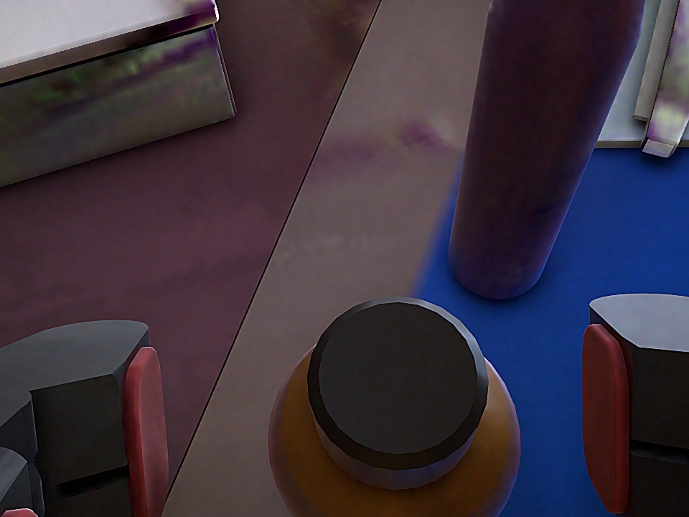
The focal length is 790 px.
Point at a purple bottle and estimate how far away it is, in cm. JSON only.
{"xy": [542, 70], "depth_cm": 16.0}
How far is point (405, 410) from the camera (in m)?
0.121
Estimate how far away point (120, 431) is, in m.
0.141
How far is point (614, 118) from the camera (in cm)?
28.6
